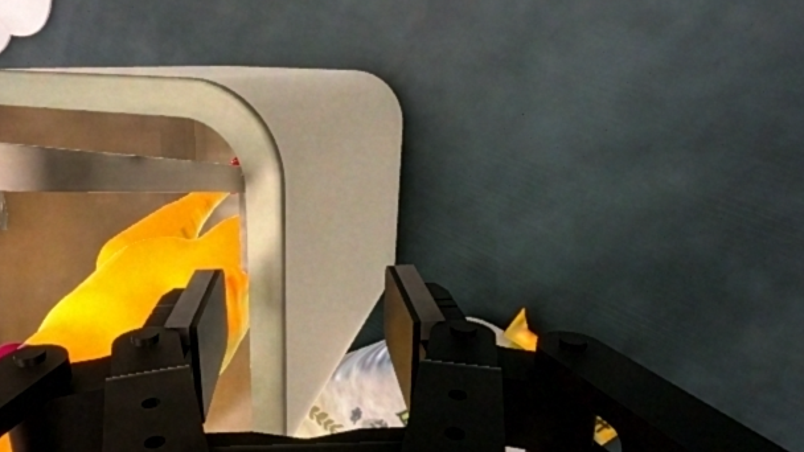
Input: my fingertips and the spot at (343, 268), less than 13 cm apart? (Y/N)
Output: Y
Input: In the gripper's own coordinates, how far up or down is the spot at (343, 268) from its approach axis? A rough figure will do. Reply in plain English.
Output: The up/down offset of the spot at (343, 268) from the tool axis, in the gripper's frame, is 2 cm down.
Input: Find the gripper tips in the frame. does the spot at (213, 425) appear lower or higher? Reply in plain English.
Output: In the frame, the spot at (213, 425) appears lower than the gripper tips.
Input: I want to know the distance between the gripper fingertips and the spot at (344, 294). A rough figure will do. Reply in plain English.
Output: Measured at the fingertips, my distance to the spot at (344, 294) is 9 cm.
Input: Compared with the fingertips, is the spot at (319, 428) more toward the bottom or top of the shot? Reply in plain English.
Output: The spot at (319, 428) is closer to the bottom edge than the fingertips.
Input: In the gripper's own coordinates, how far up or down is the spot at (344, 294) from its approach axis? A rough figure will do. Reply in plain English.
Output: In the gripper's frame, the vertical correction needed to align with the spot at (344, 294) is 3 cm down.
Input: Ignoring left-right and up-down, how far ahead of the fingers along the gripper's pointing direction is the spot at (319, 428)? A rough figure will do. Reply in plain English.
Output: For the fingertips to be even with the spot at (319, 428), the arm must advance 15 cm.
